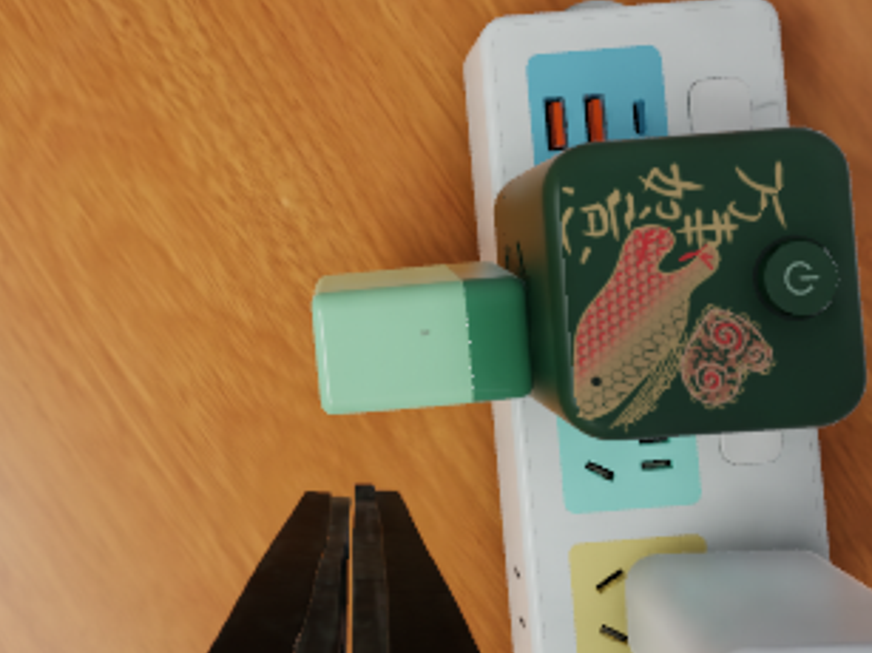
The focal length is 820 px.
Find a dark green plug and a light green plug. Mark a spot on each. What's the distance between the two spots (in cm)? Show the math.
Dark green plug: pixel (728, 322), depth ≈ 15.2 cm
Light green plug: pixel (362, 364), depth ≈ 17.1 cm
Gap across the image ≈ 6.8 cm
Depth gap = 17.1 − 15.2 = 1.9 cm
Distance = √(gap across the image² + depth gap²) = √(6.8² + 1.9²) = 7.1 cm
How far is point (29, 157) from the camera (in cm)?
24.0
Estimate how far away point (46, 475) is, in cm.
23.8
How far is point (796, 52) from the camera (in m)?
0.24
